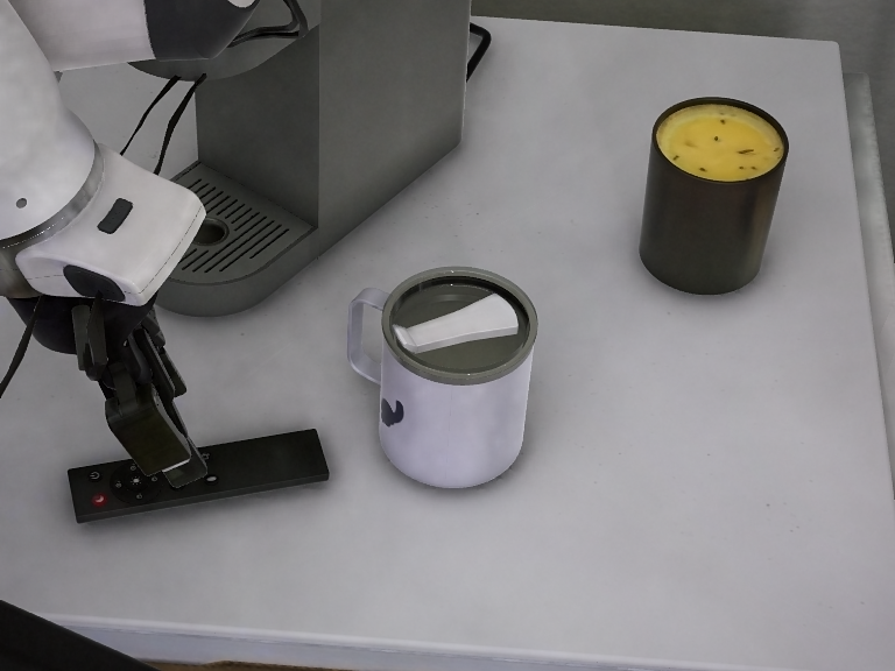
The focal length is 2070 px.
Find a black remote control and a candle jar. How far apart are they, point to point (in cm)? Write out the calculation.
Black remote control: pixel (110, 493), depth ≈ 121.1 cm
Candle jar: pixel (705, 234), depth ≈ 133.0 cm
Difference across the image ≈ 39.6 cm
Depth difference = 133.0 - 121.1 = 11.9 cm
Distance = sqrt(difference across the image^2 + depth difference^2) = sqrt(39.6^2 + 11.9^2) = 41.3 cm
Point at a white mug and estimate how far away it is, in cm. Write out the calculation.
Position in the image: (477, 450)
Edge pixels: (353, 368), (524, 430)
Size in the image = sqrt((524 - 353)^2 + (430 - 368)^2) = 182 px
True size ≈ 11.5 cm
Depth = focal length * true size / size in the image = 2070 * 11.5 / 182 = 130.8 cm
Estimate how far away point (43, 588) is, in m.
1.178
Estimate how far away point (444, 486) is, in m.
1.237
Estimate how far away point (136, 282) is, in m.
1.002
